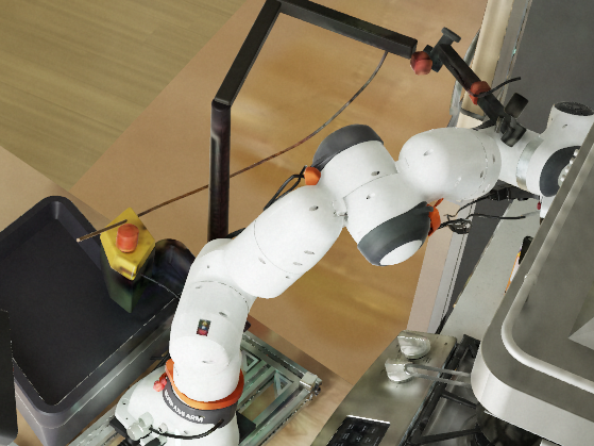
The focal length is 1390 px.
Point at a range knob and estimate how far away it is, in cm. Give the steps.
Location: (406, 341)
Opposite edges: (399, 345), (430, 345)
Span in the image = 430 - 399 = 31 px
Actual span ≈ 5.6 cm
Depth = focal length × actual span / span in the image = 1390 × 5.6 / 31 = 251.1 cm
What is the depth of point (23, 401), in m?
2.275
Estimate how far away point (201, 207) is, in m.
3.967
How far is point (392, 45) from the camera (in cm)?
245.7
